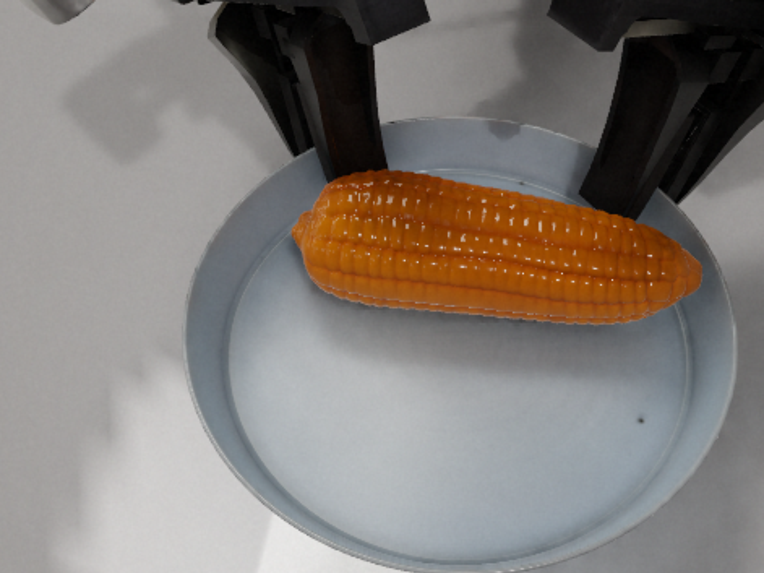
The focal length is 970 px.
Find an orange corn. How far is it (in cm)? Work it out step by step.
Location: (484, 260)
Edges: (291, 227), (702, 273)
Apparent span = sqrt((702 - 291)^2 + (273 - 227)^2) = 414 px
Physical span ≈ 13.5 cm
Distance from the camera = focal length * physical span / apparent span = 970 * 13.5 / 414 = 31.6 cm
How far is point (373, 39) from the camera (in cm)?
27.1
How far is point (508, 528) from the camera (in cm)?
29.3
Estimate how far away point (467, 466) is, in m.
0.305
